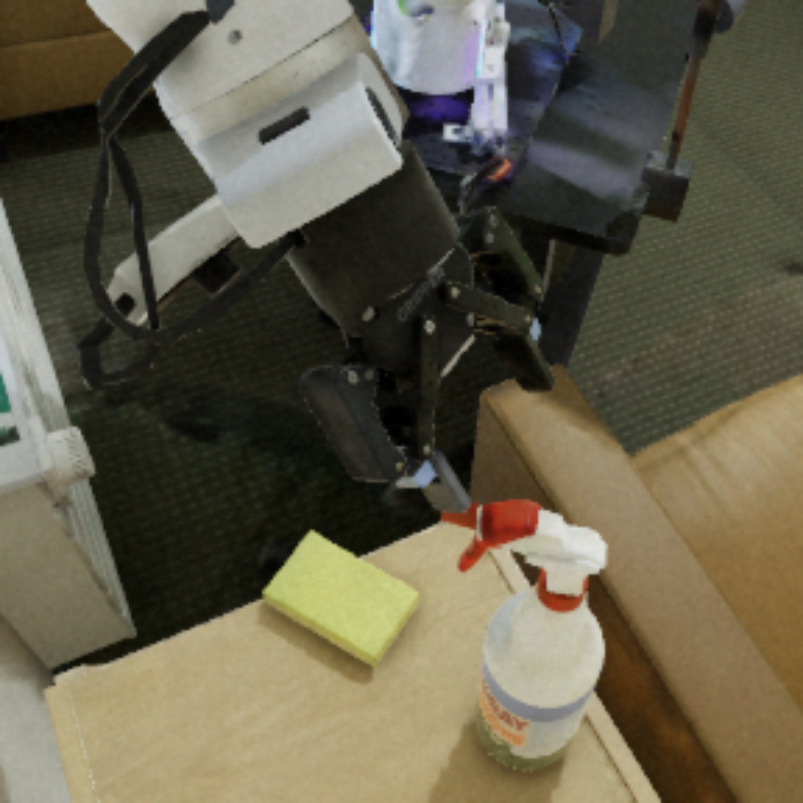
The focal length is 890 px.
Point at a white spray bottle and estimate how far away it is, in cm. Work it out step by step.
Location: (517, 681)
Edges: (482, 666), (590, 696)
Span in pixels = √((590 - 482)² + (696 - 666)²) = 112 px
True span ≈ 7.7 cm
Depth = focal length × true span / span in pixels = 890 × 7.7 / 112 = 61.2 cm
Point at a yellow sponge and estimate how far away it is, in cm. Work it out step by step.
Location: (383, 606)
Edges: (284, 563), (398, 631)
Span in pixels = √((398 - 284)² + (631 - 563)²) = 133 px
True span ≈ 11.8 cm
Depth = focal length × true span / span in pixels = 890 × 11.8 / 133 = 79.0 cm
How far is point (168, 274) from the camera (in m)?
0.395
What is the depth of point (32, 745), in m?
1.055
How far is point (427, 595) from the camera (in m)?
0.794
